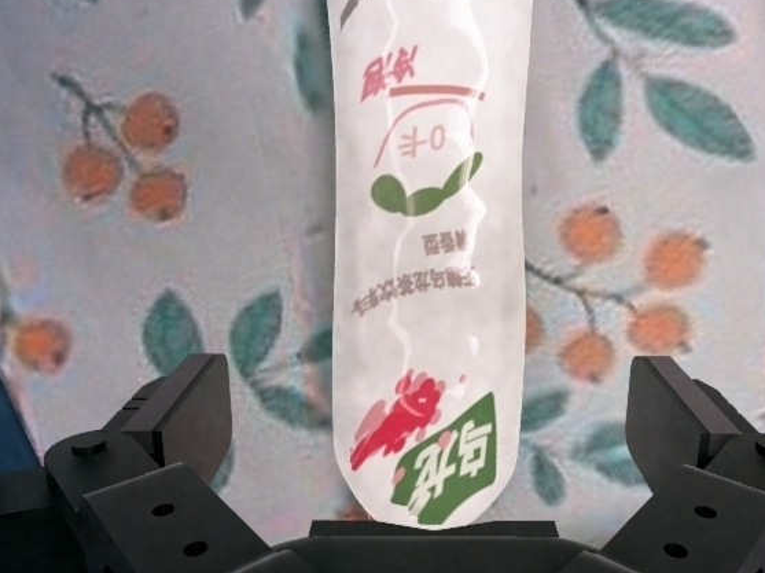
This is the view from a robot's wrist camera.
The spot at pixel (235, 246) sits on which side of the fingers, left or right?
My answer: left.
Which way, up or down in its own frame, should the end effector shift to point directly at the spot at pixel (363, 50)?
Go up.
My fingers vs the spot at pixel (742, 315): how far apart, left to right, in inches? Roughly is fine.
It comes to 4 inches to the right.
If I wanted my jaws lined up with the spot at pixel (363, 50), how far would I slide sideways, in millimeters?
Close to 17 millimeters to the left.
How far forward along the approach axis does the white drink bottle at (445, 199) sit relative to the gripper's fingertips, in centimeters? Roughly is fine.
I'd say 4 centimeters.
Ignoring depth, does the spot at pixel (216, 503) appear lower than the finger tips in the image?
Yes.
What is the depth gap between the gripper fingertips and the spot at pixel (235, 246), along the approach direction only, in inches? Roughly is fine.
Around 4 inches forward.
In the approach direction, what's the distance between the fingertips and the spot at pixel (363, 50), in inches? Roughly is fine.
The spot at pixel (363, 50) is 2 inches ahead.
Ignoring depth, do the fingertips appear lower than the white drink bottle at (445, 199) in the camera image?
Yes.
